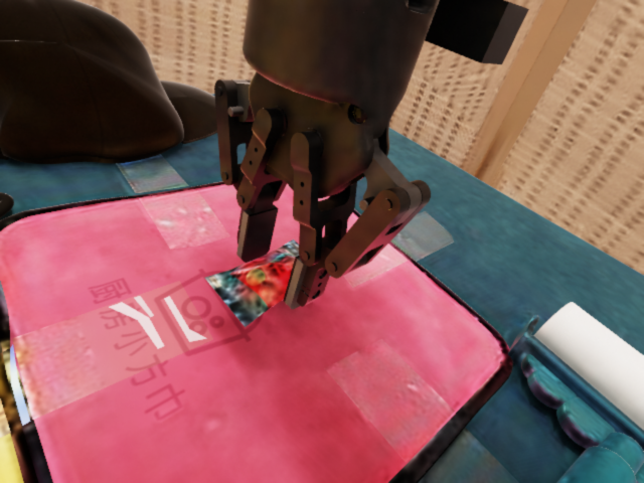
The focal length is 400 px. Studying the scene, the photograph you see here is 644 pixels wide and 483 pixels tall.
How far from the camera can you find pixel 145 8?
585mm

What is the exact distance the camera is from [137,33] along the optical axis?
59.6 cm

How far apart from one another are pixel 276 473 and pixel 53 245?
209 millimetres

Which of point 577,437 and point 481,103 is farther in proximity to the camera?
point 481,103

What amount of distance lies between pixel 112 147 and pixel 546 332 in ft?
1.247

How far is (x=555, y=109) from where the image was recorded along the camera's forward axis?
54.7 cm

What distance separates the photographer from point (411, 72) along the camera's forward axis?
0.543ft

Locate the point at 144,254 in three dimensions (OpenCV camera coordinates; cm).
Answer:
(-12.7, 0.9, 28.4)

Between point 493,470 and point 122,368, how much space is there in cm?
21.4

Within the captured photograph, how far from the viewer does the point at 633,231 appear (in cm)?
55.8

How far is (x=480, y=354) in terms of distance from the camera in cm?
28.9

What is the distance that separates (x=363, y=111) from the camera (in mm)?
160

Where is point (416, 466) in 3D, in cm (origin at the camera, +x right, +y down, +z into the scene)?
(5.0, 12.0, 21.1)

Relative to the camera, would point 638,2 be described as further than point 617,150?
No

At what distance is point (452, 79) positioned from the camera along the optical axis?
24.55 inches

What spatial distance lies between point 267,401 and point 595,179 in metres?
0.561

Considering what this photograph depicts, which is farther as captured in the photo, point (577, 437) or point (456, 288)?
point (456, 288)
